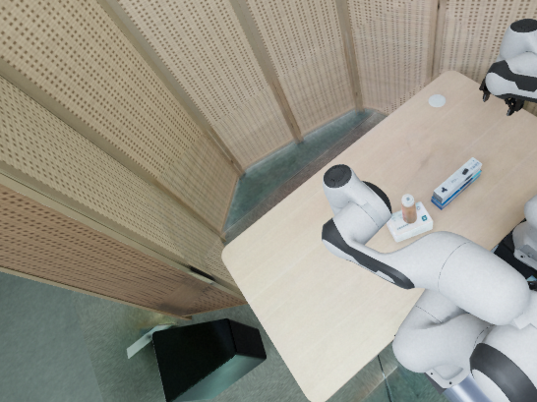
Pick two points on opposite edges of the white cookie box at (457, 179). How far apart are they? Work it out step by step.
True size ~ 21.5 cm
Edge pixels: (435, 199), (478, 161)
Size in pixels = sqrt((478 - 435)**2 + (199 - 161)**2) = 57 px
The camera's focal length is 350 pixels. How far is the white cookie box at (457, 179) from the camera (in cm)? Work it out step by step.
Distance = focal length * true size / size in pixels = 350 * 21.5 / 57 = 132.0 cm
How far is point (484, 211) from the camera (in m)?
1.32
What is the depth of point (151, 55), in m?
1.61
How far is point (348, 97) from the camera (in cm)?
245.0
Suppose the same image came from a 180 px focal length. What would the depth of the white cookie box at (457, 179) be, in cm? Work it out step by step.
Distance = focal length * true size / size in pixels = 180 * 21.5 / 57 = 67.9 cm
